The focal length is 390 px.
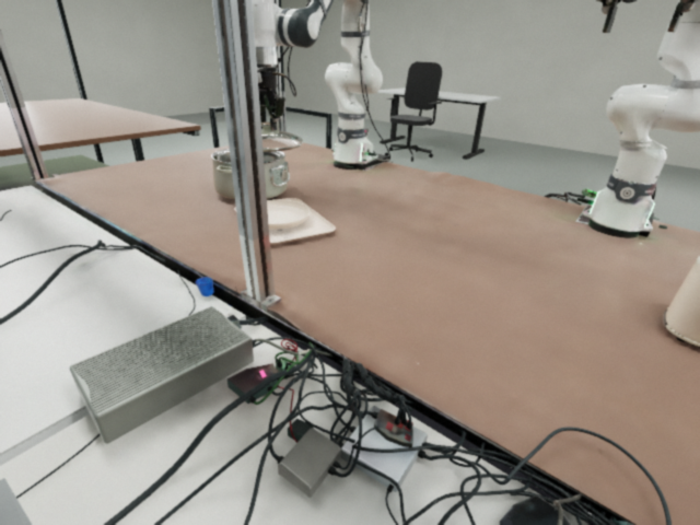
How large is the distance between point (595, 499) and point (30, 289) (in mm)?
1086

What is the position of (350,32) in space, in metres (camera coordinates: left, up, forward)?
(-0.002, 0.872, 1.482)

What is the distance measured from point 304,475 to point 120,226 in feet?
3.021

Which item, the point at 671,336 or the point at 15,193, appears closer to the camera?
the point at 671,336

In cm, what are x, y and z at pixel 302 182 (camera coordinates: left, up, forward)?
(18.7, 31.5, 153.5)

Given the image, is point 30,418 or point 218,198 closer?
point 30,418

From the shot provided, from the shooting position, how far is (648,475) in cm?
47.6

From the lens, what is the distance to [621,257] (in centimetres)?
105.1

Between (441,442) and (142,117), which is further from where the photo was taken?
(142,117)

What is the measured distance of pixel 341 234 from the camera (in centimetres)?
111.2

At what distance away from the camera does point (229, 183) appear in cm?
125.3

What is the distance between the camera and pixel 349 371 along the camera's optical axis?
62.7 centimetres

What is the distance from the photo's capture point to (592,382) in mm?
639

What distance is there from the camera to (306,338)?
28.59 inches

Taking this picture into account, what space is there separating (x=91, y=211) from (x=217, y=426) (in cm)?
95.6

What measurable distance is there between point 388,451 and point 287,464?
13.1cm

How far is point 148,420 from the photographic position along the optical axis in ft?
1.844
